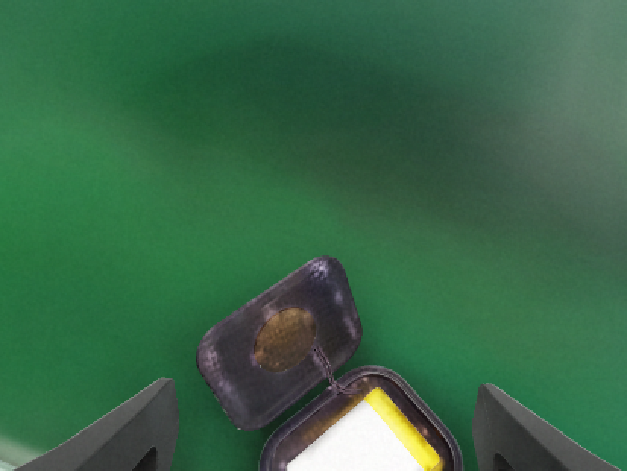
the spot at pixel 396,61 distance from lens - 22 centimeters
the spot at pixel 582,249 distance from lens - 18 centimeters
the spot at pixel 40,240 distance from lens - 16 centimeters
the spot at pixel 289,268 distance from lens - 16 centimeters
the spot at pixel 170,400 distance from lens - 11 centimeters
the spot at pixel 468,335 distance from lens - 16 centimeters
